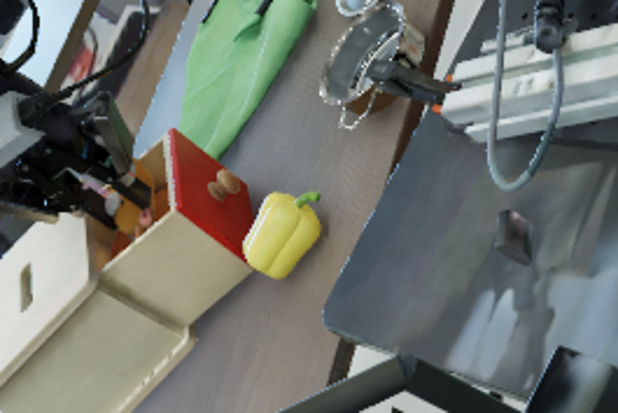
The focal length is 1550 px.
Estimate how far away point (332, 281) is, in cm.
115.5
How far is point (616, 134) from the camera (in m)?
0.929
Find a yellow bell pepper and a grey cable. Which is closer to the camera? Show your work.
Yellow bell pepper: at (276, 239), depth ≈ 118.4 cm
Grey cable: at (495, 96), depth ≈ 91.1 cm
Depths: 91.1 < 118.4
Answer: grey cable
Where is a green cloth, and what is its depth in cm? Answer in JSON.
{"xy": [222, 64], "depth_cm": 151.6}
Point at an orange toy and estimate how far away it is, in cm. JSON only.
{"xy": [129, 222], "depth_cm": 124.8}
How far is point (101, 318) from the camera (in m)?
1.216
